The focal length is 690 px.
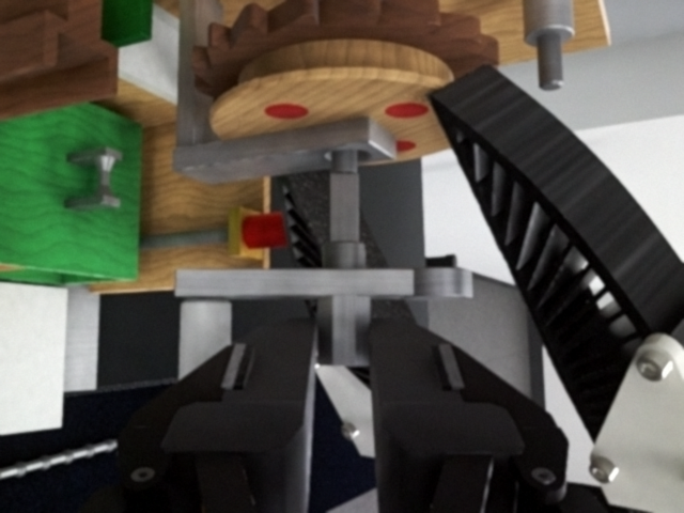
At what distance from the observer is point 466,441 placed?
13.2 centimetres

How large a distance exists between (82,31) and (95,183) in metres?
0.126

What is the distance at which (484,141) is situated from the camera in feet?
0.583

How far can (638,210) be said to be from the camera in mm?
182

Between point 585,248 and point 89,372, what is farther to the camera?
point 89,372

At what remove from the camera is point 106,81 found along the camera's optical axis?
9.17 inches

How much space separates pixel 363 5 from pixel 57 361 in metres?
0.280

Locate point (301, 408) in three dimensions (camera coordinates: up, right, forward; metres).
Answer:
(-0.032, -0.008, 0.145)

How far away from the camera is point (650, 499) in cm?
19.1

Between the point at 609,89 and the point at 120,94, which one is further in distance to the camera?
the point at 609,89

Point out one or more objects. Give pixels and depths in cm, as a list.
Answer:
- chain [18, 469]: 36.6 cm
- crank [336, 293]: 20.4 cm

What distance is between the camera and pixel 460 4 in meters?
0.260

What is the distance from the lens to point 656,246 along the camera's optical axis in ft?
0.590

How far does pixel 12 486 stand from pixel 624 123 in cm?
112.2

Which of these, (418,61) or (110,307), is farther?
(110,307)

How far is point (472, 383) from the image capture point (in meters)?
0.156

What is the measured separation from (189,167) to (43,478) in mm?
247

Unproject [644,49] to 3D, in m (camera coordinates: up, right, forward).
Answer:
(0.354, 0.519, 1.186)
